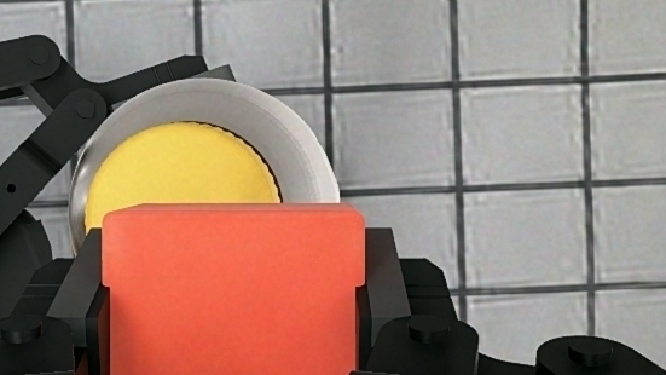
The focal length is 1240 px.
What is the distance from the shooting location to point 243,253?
16.5 centimetres

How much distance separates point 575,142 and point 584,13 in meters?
0.047

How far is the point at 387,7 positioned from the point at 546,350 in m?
0.326

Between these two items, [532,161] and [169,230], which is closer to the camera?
[169,230]

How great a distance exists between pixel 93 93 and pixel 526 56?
0.184 metres

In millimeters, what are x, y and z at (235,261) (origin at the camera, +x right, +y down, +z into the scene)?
(-13, 10, 165)

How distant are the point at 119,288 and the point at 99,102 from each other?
0.182 metres

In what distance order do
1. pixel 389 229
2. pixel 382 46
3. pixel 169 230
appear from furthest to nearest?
1. pixel 382 46
2. pixel 389 229
3. pixel 169 230

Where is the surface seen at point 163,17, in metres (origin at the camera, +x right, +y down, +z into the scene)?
(-0.063, -0.063, 0.460)

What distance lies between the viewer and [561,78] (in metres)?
0.460

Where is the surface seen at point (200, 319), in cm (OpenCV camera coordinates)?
(-1.8, 1.8, 16.5)

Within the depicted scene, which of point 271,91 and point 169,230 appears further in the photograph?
point 271,91

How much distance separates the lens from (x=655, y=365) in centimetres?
14.2

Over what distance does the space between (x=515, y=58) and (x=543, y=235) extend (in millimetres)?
66

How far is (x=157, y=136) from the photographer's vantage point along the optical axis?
0.246m

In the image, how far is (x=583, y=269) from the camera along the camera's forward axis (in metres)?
0.461

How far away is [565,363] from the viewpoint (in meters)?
0.142

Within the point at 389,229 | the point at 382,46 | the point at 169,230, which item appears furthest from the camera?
the point at 382,46

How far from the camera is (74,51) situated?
0.460m

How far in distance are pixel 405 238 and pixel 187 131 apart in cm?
22.4

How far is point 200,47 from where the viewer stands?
0.460 m

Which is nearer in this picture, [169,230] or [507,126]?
[169,230]

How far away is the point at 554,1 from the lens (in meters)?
0.460
